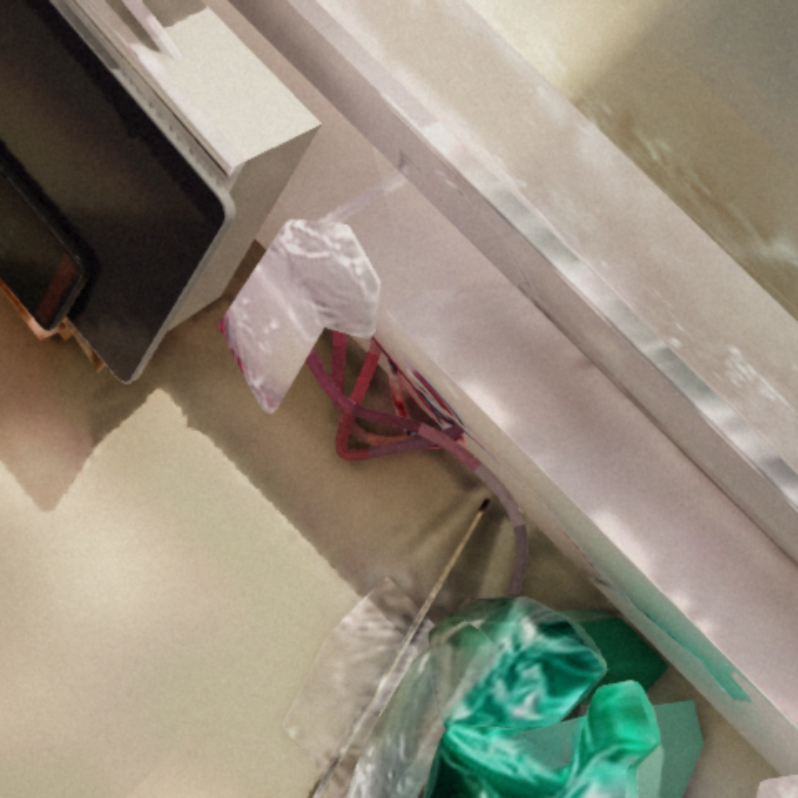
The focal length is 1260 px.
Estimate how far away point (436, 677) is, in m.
0.80
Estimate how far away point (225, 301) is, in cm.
89.4
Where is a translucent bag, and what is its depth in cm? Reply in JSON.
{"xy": [306, 256], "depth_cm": 71.4}
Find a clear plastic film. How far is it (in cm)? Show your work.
Location: (348, 665)
Edge pixels: (301, 749), (395, 585)
Apparent size = sqrt((395 - 301)^2 + (749 - 585)^2) = 189 px
Actual size ≈ 12.6 cm
Distance = focal length * actual size / apparent size = 1260 * 12.6 / 189 = 84.0 cm
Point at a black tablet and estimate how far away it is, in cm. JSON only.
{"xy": [100, 130], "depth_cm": 71.7}
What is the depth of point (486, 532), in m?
0.87
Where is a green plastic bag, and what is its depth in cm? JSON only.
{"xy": [486, 755], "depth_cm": 74.3}
